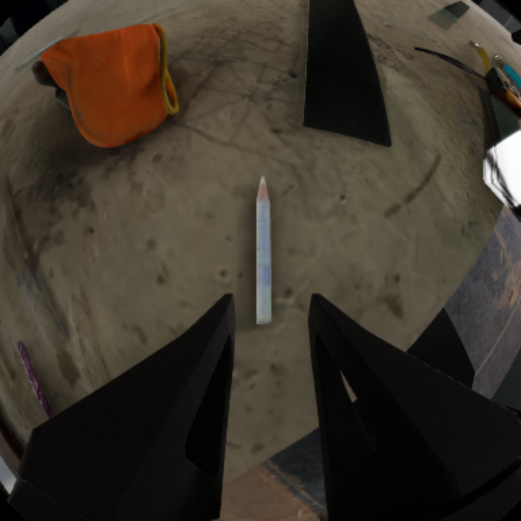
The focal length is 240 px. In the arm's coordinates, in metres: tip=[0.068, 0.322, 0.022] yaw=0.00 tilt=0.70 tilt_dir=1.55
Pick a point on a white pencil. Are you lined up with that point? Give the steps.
White pencil: at (263, 267)
Going straight down, the gripper lands at: (269, 304)
Error right in the picture ≈ -0.003 m
Error up in the picture ≈ 0.019 m
Picture right, in the arm's axes = (cos(yaw), sin(yaw)) = (cos(0.00), sin(0.00)) = (1.000, 0.000)
Picture up, in the arm's axes = (-sin(yaw), cos(yaw)) = (0.000, 1.000)
Move = error right × picture right + error up × picture up = -0.003 × (1.000, 0.000) + 0.019 × (0.000, 1.000) = (-0.003, 0.019) m
New position = tip + move = (0.068, 0.322) + (-0.003, 0.019) = (0.065, 0.341) m
Distance to move = √((-0.003)² + 0.019²) = 0.019 m
Lined up (within 0.02 m)? 0.019 < 0.02, so yes
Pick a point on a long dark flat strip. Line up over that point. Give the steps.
Long dark flat strip: at (342, 87)
Going straight down, the gripper lands at: (269, 304)
Error right in the picture ≈ 0.061 m
Error up in the picture ≈ 0.162 m
Picture right, in the arm's axes = (cos(yaw), sin(yaw)) = (cos(0.00), sin(0.00)) = (1.000, 0.000)
Picture up, in the arm's axes = (-sin(yaw), cos(yaw)) = (0.000, 1.000)
Move = error right × picture right + error up × picture up = 0.061 × (1.000, 0.000) + 0.162 × (0.000, 1.000) = (0.061, 0.162) m
New position = tip + move = (0.068, 0.322) + (0.061, 0.162) = (0.129, 0.484) m
Distance to move = √(0.061² + 0.162²) = 0.173 m
Already lined up (within 0.02 m)? 0.173 ≥ 0.02, so no
